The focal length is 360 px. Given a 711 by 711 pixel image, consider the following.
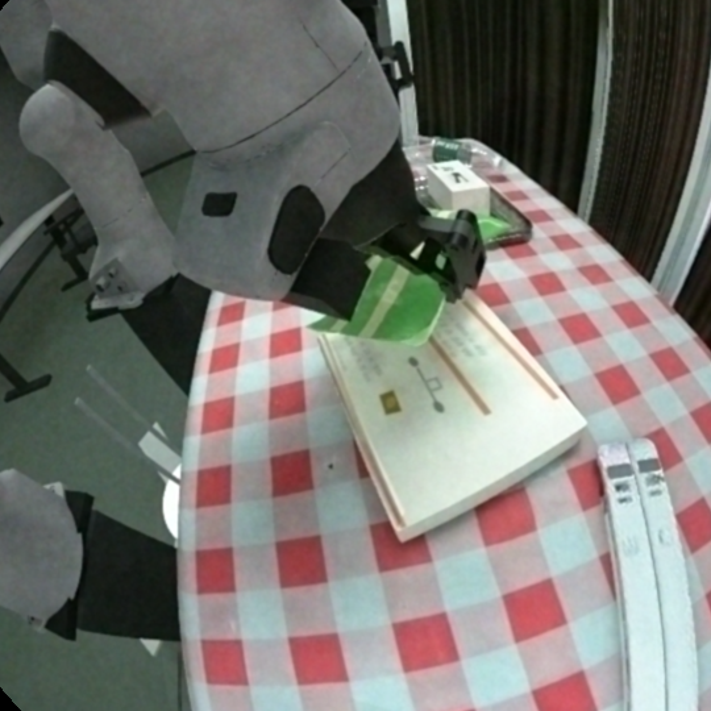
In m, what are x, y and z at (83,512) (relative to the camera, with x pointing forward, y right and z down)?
(0.302, -0.309, 0.172)

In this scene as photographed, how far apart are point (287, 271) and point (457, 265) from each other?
11.8 cm

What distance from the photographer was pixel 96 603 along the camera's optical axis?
260mm

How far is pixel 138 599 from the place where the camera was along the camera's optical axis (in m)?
0.323

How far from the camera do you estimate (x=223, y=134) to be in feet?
0.347

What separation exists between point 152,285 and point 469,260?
541 millimetres

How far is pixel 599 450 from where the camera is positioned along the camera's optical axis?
23.5cm

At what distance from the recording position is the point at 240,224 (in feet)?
0.401

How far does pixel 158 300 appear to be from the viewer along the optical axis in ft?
1.776

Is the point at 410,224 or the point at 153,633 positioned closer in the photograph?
the point at 410,224

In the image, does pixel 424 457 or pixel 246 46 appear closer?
pixel 246 46

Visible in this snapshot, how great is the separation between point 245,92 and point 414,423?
9.42 inches

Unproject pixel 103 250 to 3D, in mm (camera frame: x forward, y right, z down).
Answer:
(494, -429, -169)

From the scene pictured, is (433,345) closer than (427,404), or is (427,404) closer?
(427,404)

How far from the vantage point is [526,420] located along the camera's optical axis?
0.253 m

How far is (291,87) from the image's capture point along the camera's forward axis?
94mm

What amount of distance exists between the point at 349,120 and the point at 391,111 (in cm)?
2.9
